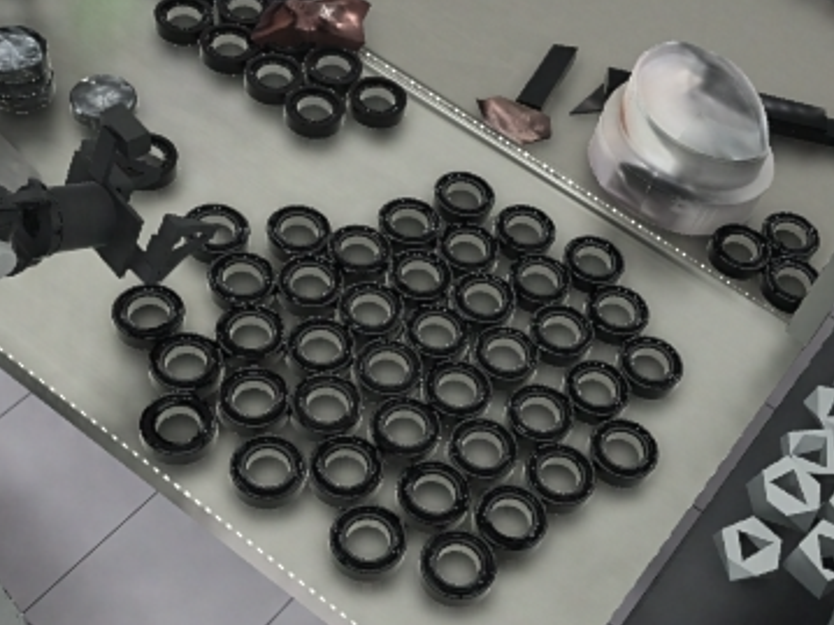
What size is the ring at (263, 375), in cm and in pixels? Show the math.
Actual size: about 7.2 cm
Edge pixels: (216, 401), (290, 401)
Size in pixels = 290 - 216 = 74 px
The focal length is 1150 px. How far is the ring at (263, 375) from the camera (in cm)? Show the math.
Distance = focal length * actual size / size in pixels = 1150 * 7.2 / 74 = 111.9 cm
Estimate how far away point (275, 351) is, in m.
1.178
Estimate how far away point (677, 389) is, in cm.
126.3
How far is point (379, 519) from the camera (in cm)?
109.1
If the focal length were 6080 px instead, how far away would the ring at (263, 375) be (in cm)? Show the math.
Distance = focal length * actual size / size in pixels = 6080 * 7.2 / 74 = 591.6 cm
